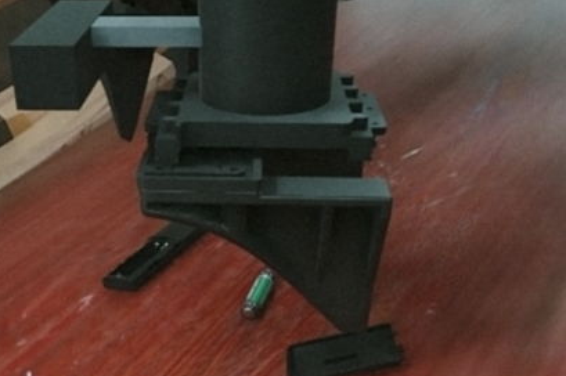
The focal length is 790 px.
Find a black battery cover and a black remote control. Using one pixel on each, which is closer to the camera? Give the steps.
Black battery cover: at (372, 346), depth ≈ 41.1 cm
Black remote control: at (181, 234), depth ≈ 58.9 cm
Compare the depths: 41.1 < 58.9
Answer: black battery cover
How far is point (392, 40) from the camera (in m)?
0.904
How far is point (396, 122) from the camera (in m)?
0.679
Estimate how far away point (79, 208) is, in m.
0.755
